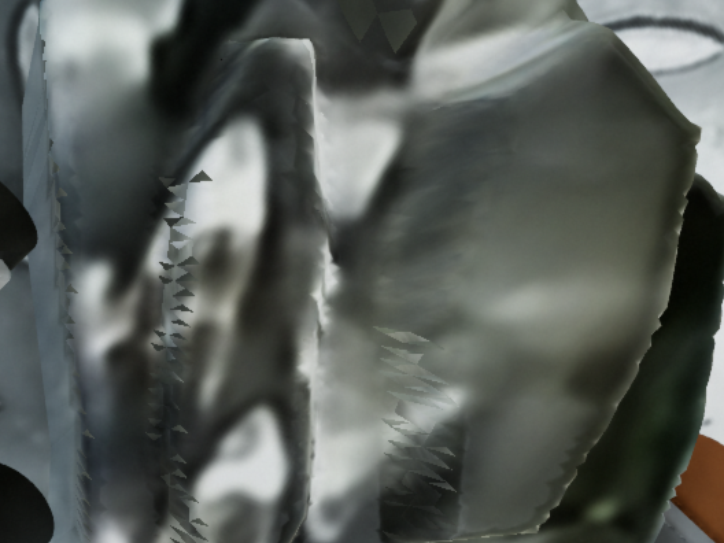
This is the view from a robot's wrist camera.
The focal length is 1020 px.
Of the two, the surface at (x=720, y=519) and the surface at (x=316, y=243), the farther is the surface at (x=720, y=519).
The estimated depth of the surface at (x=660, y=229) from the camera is 100 mm.
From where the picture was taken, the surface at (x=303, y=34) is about 107 mm away.
